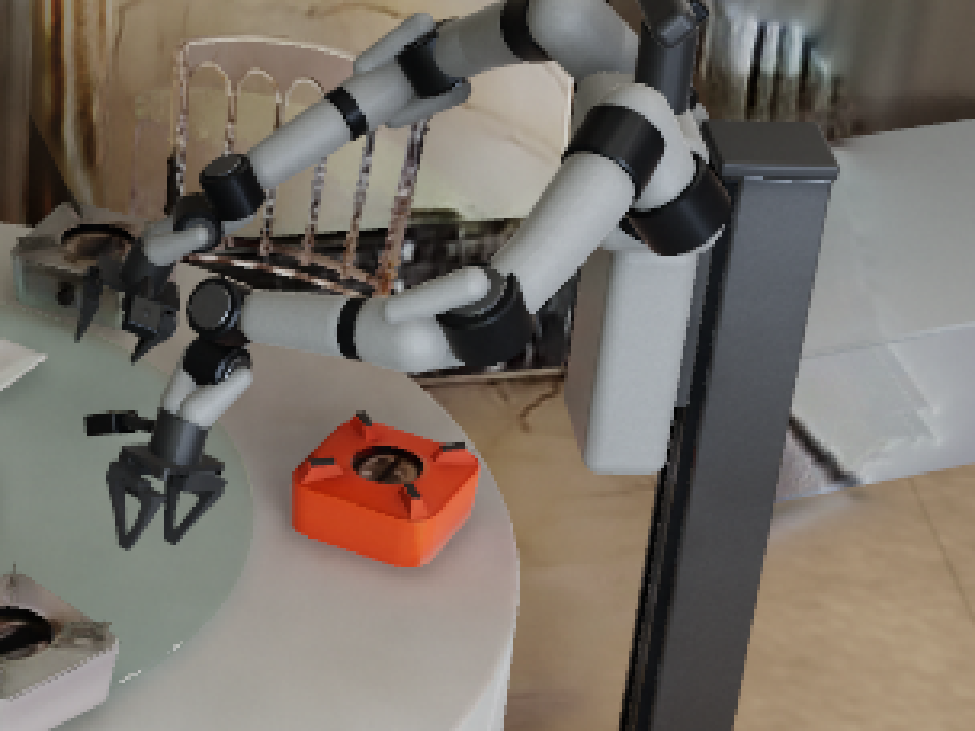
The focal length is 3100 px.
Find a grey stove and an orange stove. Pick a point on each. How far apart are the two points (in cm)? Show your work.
Grey stove: pixel (20, 639), depth ≈ 313.7 cm
Orange stove: pixel (360, 492), depth ≈ 342.4 cm
Difference across the image ≈ 39.4 cm
Depth difference = 342.4 - 313.7 = 28.7 cm
Distance = √(difference across the image² + depth difference²) = √(39.4² + 28.7²) = 48.7 cm
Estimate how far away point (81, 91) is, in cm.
501.6
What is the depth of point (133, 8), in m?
4.783
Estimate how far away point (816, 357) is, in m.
4.869
